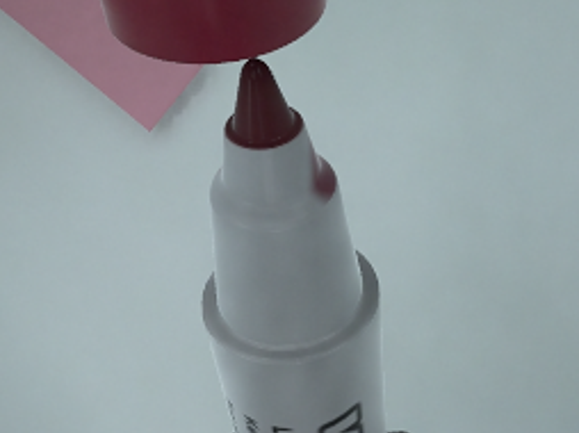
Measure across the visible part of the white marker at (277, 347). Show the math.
Physical size: about 1.6 cm
Edge pixels: (212, 351), (382, 343)
Size in the image = sqrt((382 - 212)^2 + (351 - 343)^2) = 170 px
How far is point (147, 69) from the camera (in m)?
0.235
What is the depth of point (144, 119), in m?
0.236
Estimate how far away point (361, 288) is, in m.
0.080
